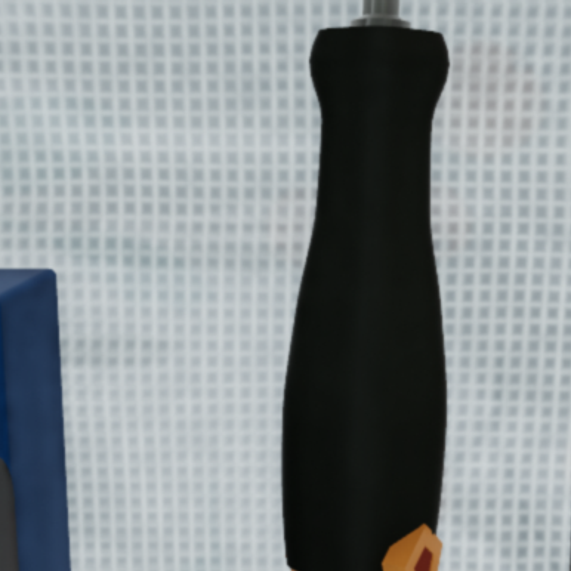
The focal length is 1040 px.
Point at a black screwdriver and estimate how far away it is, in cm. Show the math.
Location: (366, 480)
Opposite edges: (296, 307), (442, 308)
Size in the image = sqrt((442 - 296)^2 + (308 - 307)^2) = 146 px
True size ≈ 2.4 cm
Distance from the camera = focal length * true size / size in the image = 1040 * 2.4 / 146 = 17.1 cm
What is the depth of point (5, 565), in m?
0.084
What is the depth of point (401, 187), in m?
0.167
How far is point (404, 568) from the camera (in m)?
0.169
